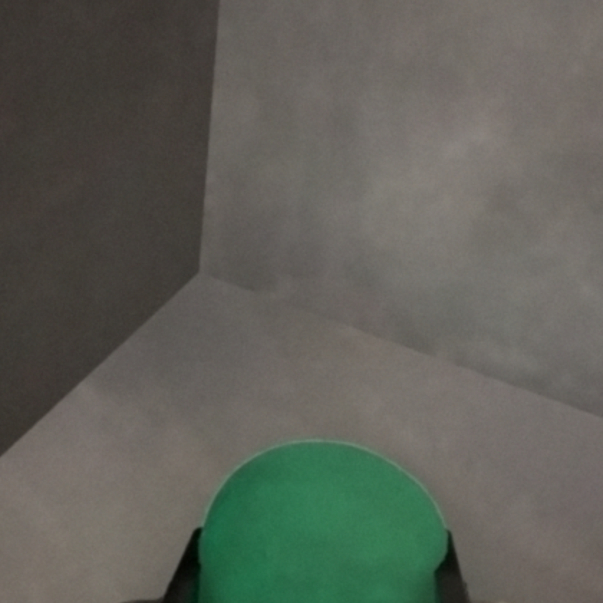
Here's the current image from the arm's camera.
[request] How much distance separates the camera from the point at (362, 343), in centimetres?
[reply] 32.5
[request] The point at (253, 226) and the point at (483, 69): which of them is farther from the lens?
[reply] point at (253, 226)
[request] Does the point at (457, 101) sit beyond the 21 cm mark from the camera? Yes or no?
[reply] yes
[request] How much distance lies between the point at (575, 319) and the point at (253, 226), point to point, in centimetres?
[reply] 15.3
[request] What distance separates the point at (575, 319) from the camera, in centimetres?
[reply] 28.6
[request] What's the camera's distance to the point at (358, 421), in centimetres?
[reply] 28.3
